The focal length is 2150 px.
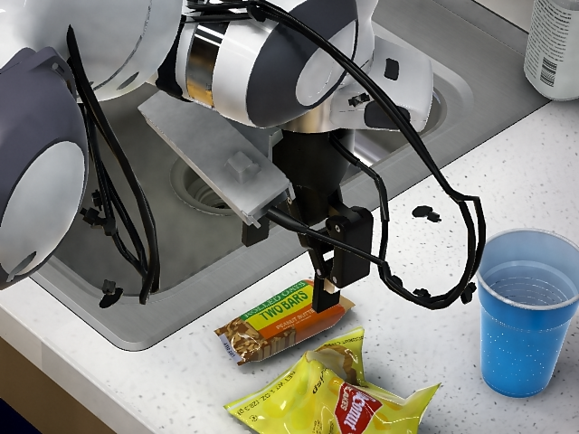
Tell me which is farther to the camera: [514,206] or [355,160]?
[514,206]

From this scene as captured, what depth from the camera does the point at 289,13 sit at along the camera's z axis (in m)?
1.326

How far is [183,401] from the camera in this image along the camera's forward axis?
5.603 feet

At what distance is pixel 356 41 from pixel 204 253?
67.4cm

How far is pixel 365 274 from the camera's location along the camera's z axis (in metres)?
1.536

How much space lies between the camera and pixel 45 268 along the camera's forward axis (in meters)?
1.811

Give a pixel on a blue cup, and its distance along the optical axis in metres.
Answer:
(535, 304), 1.741 metres

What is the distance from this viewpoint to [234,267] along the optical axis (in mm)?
1824

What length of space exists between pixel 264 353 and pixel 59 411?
22.7 cm

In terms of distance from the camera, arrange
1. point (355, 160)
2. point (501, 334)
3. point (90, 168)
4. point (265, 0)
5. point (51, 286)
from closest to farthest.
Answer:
point (265, 0) → point (355, 160) → point (501, 334) → point (51, 286) → point (90, 168)

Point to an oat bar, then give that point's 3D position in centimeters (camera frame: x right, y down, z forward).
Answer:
[242,338], at (-3.8, 9.9, 173.9)

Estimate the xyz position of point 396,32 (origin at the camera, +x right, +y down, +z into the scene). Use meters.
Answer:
(0.105, -0.180, 2.093)

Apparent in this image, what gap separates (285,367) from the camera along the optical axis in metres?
1.743

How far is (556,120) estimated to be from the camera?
6.584 ft

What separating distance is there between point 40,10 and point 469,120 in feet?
3.293

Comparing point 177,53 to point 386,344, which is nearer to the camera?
point 177,53

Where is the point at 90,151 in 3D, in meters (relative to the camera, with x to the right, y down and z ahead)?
(-0.115, -0.038, 1.246)

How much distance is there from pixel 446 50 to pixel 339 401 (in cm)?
53.4

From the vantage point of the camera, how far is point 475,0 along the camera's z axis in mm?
2142
